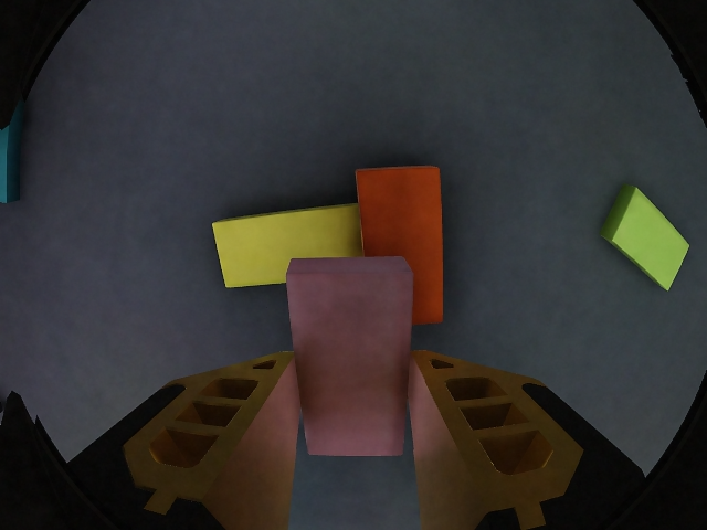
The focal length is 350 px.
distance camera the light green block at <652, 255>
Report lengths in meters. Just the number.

0.137

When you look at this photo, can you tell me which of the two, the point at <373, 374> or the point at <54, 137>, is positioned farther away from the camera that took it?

point at <54, 137>

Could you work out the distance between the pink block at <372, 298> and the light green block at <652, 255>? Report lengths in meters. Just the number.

0.163

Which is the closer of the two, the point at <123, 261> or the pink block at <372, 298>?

pink block at <372, 298>

